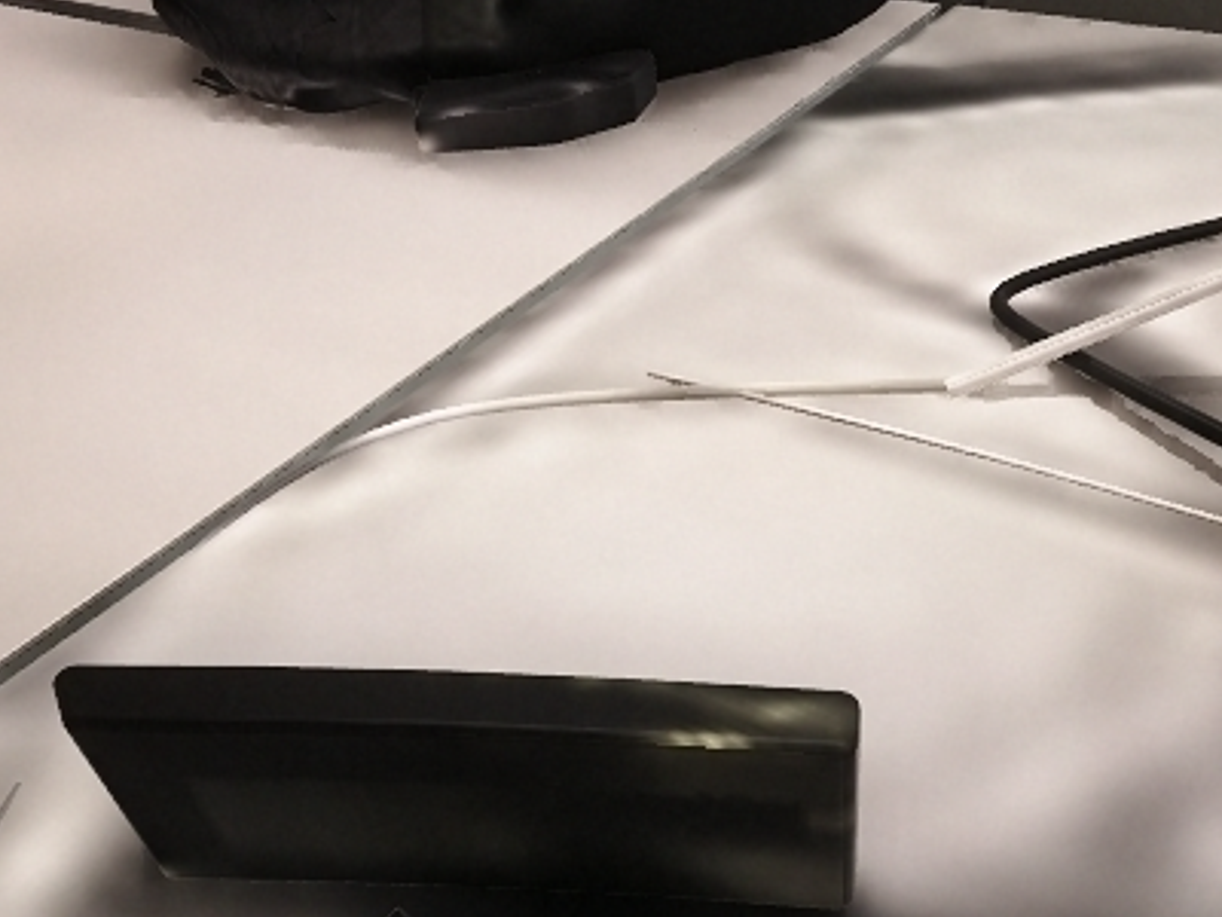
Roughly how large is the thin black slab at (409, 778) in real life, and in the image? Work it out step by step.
Real span ≈ 12.0 cm
Edge pixels: (88, 764), (857, 798)
Apparent span = √((857 − 88)² + (798 − 764)²) = 770 px
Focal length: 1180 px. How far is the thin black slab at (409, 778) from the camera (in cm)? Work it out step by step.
Depth = focal length × real span / apparent span = 1180 × 12.0 / 770 = 18.4 cm
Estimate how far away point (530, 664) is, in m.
0.242
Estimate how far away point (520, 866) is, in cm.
19.5
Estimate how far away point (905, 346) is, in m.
0.324
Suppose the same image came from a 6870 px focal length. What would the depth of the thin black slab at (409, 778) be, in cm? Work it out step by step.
Depth = focal length × real span / apparent span = 6870 × 12.0 / 770 = 107.1 cm
